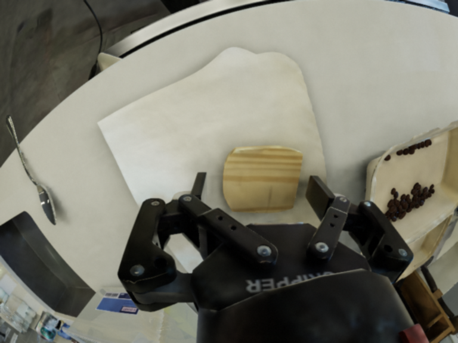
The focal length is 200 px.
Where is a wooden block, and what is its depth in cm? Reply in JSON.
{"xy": [259, 180], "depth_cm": 16.9}
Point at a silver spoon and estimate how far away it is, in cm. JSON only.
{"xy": [49, 207], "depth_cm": 18.5}
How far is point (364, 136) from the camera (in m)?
0.164
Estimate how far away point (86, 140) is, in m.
0.161
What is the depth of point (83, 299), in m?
0.500
